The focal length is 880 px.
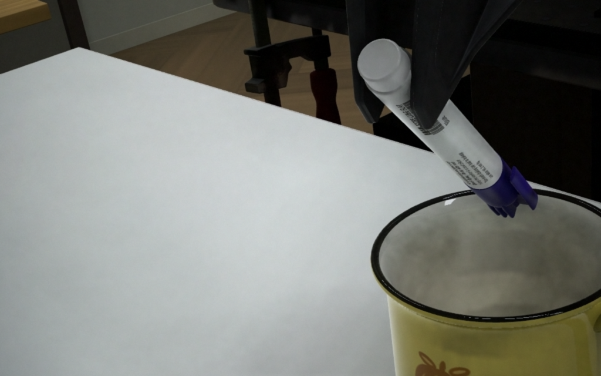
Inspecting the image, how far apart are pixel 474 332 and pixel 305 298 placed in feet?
0.617

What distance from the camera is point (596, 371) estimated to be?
0.319m

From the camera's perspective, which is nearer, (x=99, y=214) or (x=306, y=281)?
(x=306, y=281)

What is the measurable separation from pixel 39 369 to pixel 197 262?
0.380 ft

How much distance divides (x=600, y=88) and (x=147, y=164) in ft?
1.092

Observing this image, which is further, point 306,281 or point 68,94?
point 68,94

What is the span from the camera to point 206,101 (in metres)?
0.783

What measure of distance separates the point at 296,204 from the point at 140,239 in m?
0.103

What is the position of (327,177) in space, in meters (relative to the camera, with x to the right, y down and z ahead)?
(0.019, -0.008, 0.612)

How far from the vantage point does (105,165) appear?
0.688 m

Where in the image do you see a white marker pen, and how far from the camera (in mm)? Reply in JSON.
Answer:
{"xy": [391, 80], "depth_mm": 234}

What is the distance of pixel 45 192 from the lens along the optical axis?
659mm

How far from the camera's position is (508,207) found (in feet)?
1.094

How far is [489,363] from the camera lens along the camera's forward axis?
308 mm

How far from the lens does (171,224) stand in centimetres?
58.3

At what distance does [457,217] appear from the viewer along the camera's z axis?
0.377 m

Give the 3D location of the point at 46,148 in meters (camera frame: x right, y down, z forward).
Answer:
(-0.213, -0.033, 0.739)

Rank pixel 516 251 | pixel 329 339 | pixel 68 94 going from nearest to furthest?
pixel 516 251 → pixel 329 339 → pixel 68 94
